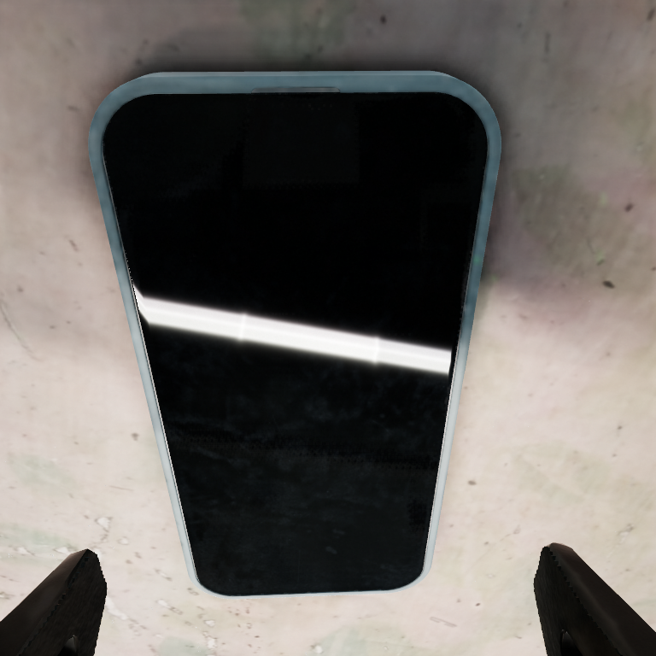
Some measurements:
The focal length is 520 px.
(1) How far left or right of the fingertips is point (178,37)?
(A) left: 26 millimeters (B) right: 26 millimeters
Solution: (A) left: 26 millimeters
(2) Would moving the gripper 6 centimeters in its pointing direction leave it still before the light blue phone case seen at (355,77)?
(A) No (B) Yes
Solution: (A) No
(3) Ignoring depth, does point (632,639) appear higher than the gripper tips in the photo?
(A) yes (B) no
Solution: (B) no
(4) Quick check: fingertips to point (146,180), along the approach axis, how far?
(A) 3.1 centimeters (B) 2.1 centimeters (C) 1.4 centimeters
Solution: (A) 3.1 centimeters
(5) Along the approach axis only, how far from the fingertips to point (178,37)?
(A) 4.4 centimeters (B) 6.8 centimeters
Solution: (A) 4.4 centimeters
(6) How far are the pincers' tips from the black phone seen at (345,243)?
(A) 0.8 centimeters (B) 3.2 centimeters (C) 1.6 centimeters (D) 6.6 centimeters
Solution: (D) 6.6 centimeters
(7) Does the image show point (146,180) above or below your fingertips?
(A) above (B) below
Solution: (A) above
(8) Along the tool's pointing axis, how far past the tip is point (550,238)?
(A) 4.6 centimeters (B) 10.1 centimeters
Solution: (A) 4.6 centimeters
